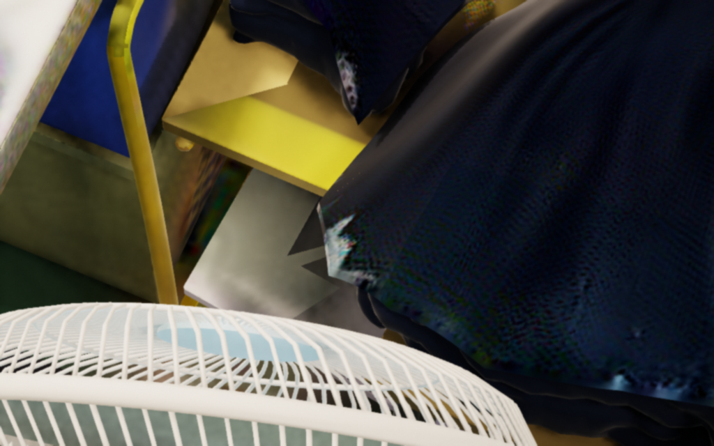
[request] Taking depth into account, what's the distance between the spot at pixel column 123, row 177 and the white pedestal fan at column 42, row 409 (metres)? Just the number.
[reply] 0.85
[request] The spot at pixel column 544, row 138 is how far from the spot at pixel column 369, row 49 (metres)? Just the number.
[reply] 0.21
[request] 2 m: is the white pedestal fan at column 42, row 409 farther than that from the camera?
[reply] Nope.
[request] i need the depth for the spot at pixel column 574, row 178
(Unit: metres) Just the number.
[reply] 1.59
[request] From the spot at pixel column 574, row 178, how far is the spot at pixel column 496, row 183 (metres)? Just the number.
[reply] 0.06
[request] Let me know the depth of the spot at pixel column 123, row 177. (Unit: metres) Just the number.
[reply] 2.03
